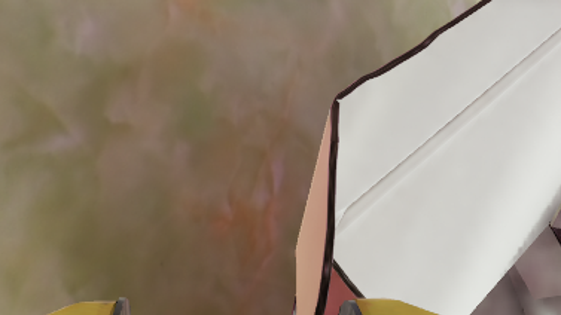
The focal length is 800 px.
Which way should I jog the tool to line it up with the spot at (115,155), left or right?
left
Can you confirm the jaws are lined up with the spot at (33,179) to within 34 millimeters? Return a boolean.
false
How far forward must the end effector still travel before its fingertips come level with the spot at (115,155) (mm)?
114 millimeters
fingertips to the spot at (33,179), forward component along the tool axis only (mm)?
98 millimeters
